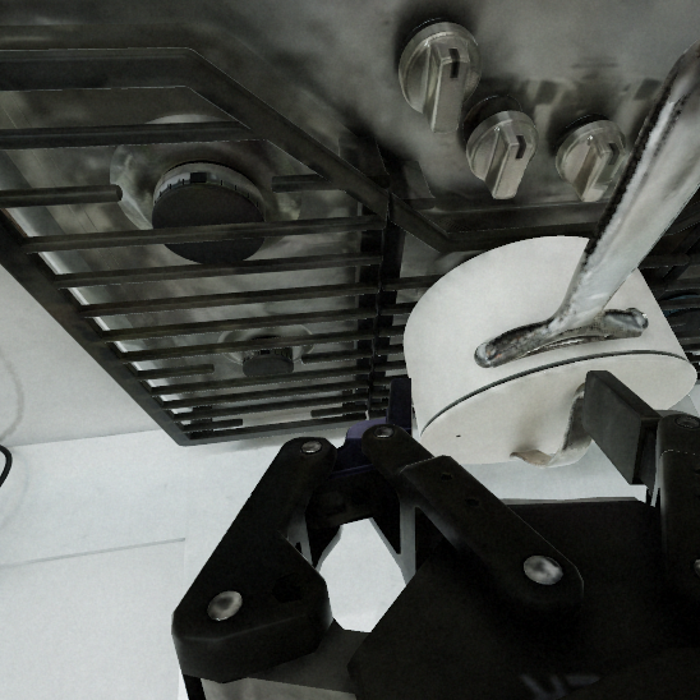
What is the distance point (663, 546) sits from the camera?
75 mm

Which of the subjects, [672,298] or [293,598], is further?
[672,298]

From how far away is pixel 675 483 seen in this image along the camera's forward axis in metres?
0.084

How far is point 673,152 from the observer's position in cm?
12.4

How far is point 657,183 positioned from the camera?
0.443 ft

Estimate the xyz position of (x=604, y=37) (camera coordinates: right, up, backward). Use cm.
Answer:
(14.5, 17.7, -25.9)

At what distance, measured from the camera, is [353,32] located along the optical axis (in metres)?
0.247

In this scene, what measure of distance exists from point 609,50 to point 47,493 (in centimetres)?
75.1

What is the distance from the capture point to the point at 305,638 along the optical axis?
0.236 feet

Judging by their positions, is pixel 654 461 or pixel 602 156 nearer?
pixel 654 461

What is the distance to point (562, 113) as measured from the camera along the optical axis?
0.978ft

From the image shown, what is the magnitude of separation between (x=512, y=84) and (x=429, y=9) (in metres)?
0.070

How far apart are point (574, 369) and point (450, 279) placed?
108 mm

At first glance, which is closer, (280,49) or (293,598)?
(293,598)

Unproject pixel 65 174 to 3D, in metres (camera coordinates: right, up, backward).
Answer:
(-0.182, 0.113, -0.320)

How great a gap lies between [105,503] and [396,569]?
1.269ft

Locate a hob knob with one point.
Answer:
(590, 175)

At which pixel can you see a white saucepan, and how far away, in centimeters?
(532, 305), 28.5 centimeters

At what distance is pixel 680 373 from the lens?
0.947 feet
